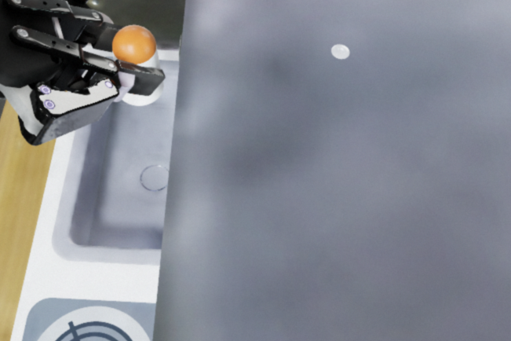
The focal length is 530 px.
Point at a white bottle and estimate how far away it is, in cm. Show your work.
Position in the image: (140, 49)
Opposite edges: (113, 42), (156, 48)
Span in pixels = √((156 − 113)² + (48 − 42)²) = 43 px
Real span ≈ 2.8 cm
Distance from the camera = focal length × real span ÷ span in pixels = 530 × 2.8 ÷ 43 = 34.5 cm
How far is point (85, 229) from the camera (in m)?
0.597
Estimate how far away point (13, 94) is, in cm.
28.3
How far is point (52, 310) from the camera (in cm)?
50.8
